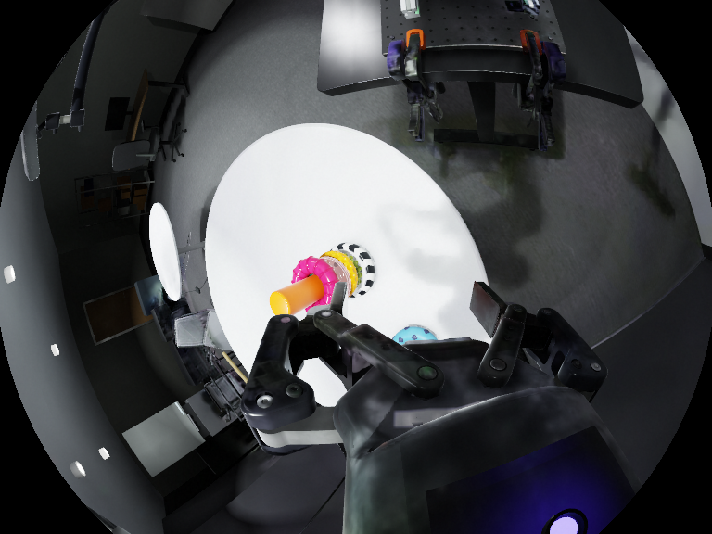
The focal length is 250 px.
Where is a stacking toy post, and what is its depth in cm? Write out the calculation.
Position in the image: (299, 298)
Edges: (291, 284), (302, 309)
Size in pixels = √((302 − 291)² + (309 − 284)²) = 27 px
Real size ≈ 3.7 cm
Depth = focal length × real size ÷ size in pixels = 250 × 3.7 ÷ 27 = 34.3 cm
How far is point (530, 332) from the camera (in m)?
0.11
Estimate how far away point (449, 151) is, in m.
1.25
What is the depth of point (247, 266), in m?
0.65
